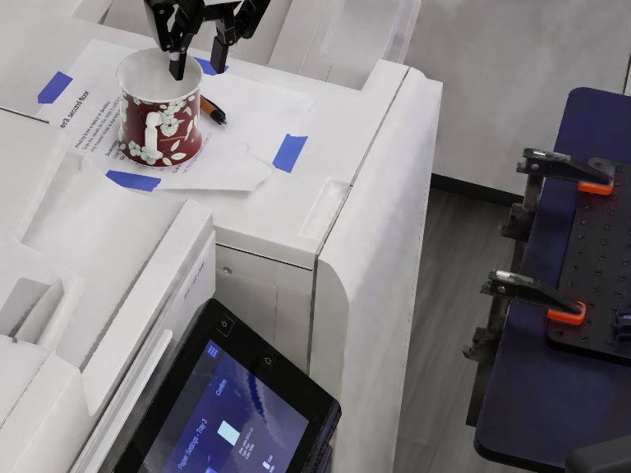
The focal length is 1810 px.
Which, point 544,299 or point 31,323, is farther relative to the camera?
point 544,299

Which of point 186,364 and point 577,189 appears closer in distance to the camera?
point 186,364

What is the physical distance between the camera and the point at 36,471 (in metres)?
1.509

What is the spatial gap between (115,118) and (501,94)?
1301 millimetres

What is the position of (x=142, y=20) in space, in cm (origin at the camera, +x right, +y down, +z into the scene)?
(-21.4, -26.9, 223.8)

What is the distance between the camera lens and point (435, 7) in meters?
3.106

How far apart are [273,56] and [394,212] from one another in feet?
0.979

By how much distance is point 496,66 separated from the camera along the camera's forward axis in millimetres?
3144

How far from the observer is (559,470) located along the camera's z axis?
5.717ft

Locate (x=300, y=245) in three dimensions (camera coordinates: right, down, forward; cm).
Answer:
(-1.6, 1.0, 187.6)

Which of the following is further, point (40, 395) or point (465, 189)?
point (465, 189)

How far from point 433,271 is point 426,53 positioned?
40.3cm

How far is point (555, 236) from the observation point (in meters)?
1.981

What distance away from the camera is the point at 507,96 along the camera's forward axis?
3.179 metres

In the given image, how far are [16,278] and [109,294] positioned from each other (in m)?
0.137

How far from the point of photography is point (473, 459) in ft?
9.751

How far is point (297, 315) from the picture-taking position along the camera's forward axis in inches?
76.41
